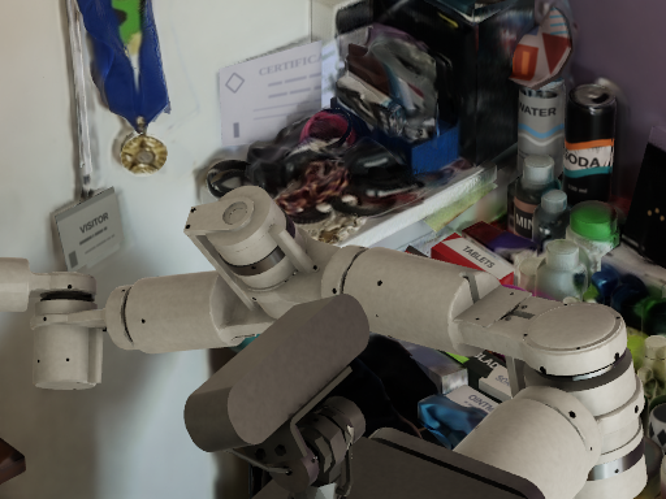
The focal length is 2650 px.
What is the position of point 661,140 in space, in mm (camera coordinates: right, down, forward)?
(382, -126, 3077)

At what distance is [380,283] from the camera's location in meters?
2.212

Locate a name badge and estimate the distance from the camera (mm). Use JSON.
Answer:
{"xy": [85, 221], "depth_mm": 3045}

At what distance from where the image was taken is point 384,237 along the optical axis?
10.189 feet

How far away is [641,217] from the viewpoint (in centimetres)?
311.3

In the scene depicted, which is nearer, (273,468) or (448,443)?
(273,468)

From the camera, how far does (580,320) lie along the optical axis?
2.112 meters

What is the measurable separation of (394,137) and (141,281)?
760mm

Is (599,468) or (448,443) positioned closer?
(599,468)

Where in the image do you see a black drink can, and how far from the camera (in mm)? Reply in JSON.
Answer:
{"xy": [589, 139], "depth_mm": 3129}

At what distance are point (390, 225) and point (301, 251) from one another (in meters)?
0.827

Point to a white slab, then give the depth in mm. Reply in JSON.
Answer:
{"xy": [407, 215], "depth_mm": 3119}

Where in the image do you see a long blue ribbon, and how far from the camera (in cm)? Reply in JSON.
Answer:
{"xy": [121, 81], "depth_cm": 297.7}

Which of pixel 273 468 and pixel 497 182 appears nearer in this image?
pixel 273 468

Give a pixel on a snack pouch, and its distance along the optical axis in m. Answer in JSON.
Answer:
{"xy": [553, 44], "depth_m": 3.172}

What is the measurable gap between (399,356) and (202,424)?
1.405m

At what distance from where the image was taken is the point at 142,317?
2.424m

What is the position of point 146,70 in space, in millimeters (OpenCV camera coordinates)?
(-211, -202, 2987)

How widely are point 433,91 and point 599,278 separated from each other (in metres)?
0.293

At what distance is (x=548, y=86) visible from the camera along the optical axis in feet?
10.434

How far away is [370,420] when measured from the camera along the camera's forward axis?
272.0 cm

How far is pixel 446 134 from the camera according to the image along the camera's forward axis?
3.175m

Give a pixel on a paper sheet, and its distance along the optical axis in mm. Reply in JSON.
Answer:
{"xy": [285, 96], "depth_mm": 3202}
